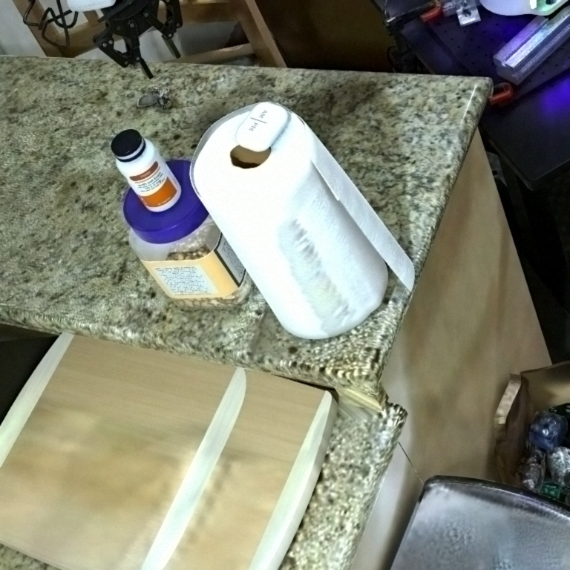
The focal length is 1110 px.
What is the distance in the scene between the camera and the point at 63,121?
5.930 feet

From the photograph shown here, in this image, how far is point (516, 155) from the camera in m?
1.738

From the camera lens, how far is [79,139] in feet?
5.800

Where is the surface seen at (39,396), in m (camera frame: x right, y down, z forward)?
(-0.356, 0.162, 1.613)

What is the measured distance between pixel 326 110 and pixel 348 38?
1.343 meters

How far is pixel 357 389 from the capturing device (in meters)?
1.355

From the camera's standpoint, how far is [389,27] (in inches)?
76.60

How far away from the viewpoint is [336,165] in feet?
4.086

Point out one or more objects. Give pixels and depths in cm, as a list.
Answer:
- white bottle (143, 177): 131.0 cm
- pill box (253, 139): 119.1 cm
- white paper towel roll (293, 234): 121.9 cm

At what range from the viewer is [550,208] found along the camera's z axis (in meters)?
2.214

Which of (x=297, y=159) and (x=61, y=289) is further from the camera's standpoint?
(x=61, y=289)

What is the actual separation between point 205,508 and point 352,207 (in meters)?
0.439

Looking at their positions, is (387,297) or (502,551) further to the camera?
(502,551)

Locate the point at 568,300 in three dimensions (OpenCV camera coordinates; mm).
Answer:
(593, 33, 2325)

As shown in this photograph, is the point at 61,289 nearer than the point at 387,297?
No

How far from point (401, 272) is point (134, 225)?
332mm

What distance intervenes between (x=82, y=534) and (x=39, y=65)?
0.857 meters

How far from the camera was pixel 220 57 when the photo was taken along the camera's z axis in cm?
232.9
